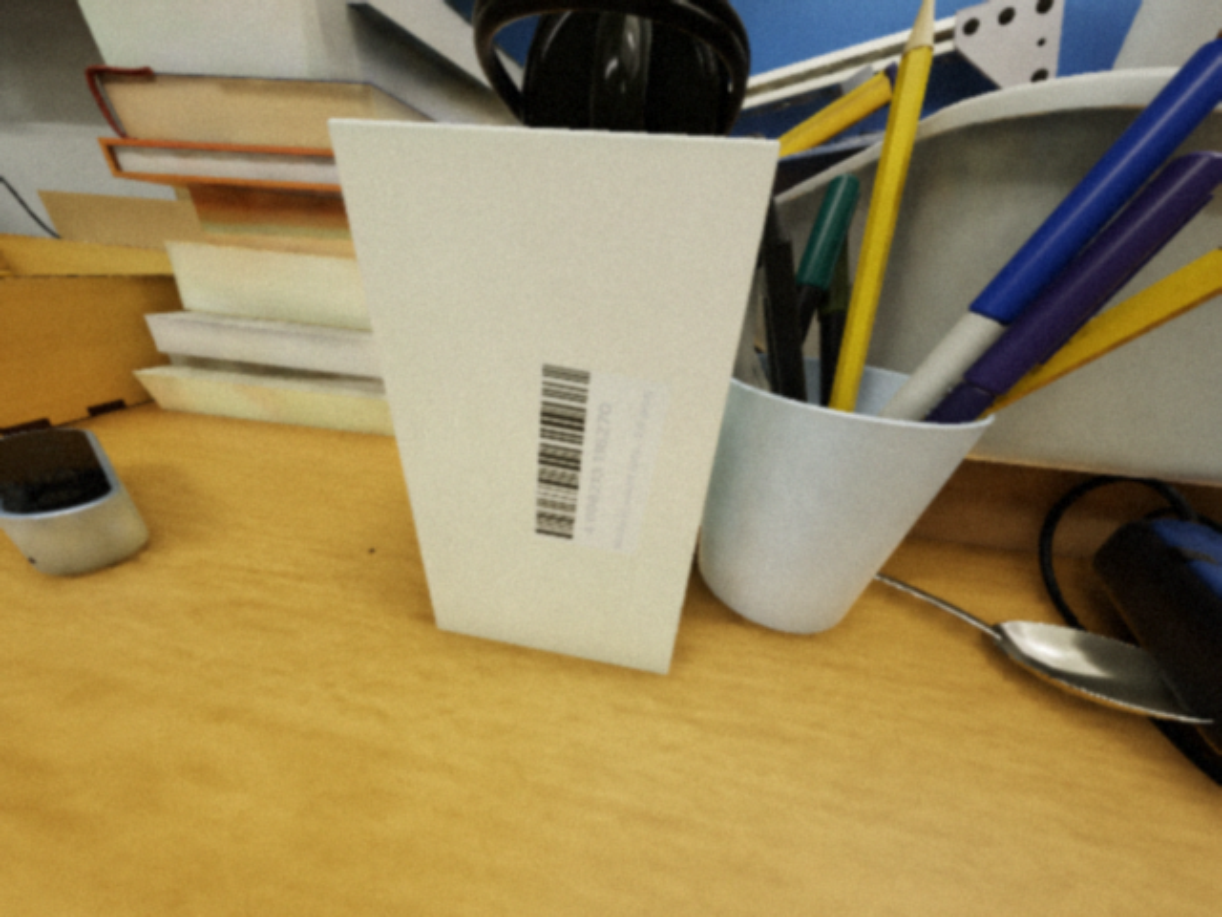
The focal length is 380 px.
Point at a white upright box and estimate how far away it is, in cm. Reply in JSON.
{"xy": [545, 312], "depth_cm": 6.9}
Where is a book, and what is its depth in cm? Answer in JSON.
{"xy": [243, 390], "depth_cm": 22.9}
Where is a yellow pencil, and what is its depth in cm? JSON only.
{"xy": [904, 94], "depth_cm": 10.4}
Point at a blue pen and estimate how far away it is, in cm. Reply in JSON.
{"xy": [915, 398], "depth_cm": 9.3}
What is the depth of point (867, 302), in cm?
11.6
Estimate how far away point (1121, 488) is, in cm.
15.9
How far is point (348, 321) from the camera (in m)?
0.229
